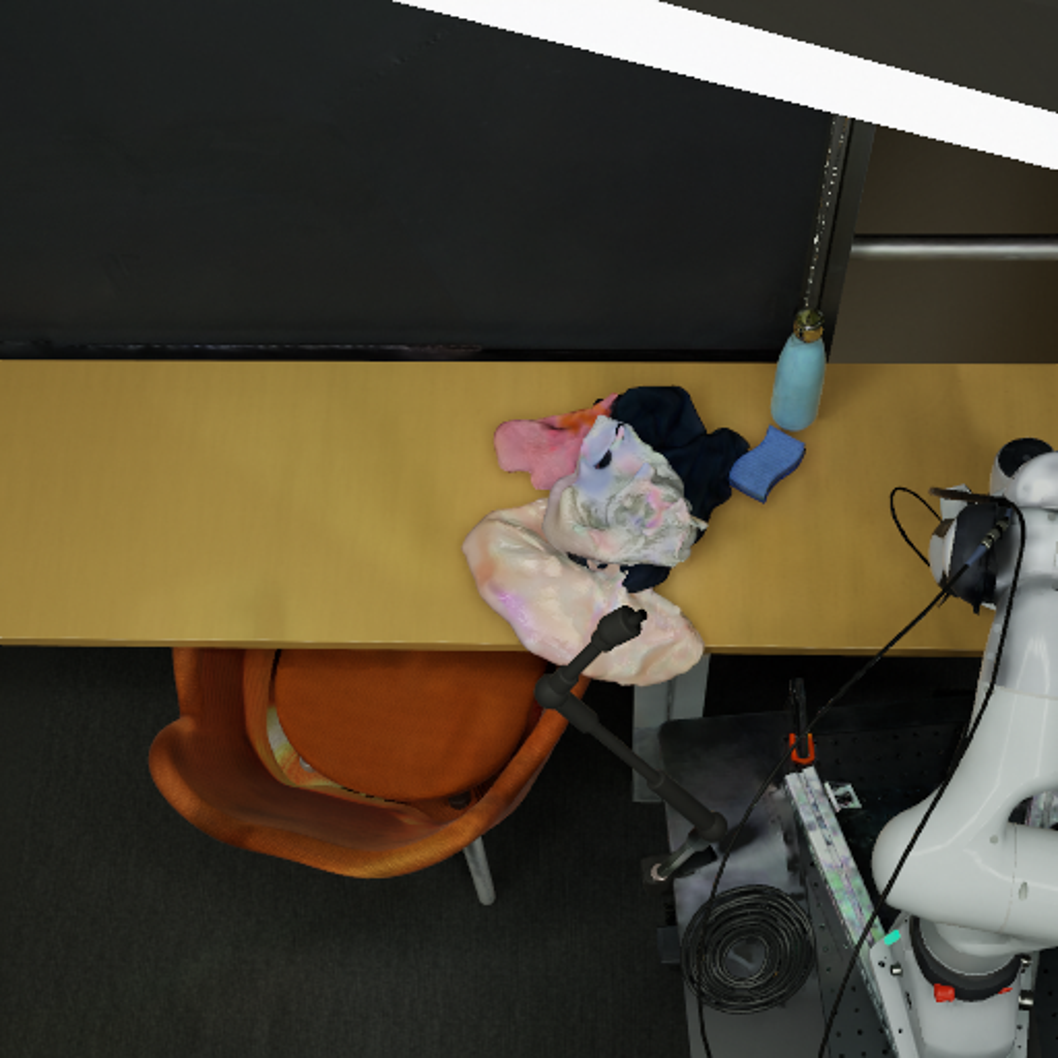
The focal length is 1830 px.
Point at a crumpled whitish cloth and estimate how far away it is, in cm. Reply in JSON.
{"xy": [625, 519], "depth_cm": 252.9}
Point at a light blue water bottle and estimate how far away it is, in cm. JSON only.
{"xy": [792, 408], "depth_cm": 261.6}
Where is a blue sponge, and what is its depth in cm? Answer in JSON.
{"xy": [773, 459], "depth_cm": 264.4}
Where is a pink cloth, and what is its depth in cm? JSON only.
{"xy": [525, 449], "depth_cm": 267.8}
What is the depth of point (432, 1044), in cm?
306.3
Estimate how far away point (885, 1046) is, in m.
2.137
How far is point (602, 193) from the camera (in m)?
2.453
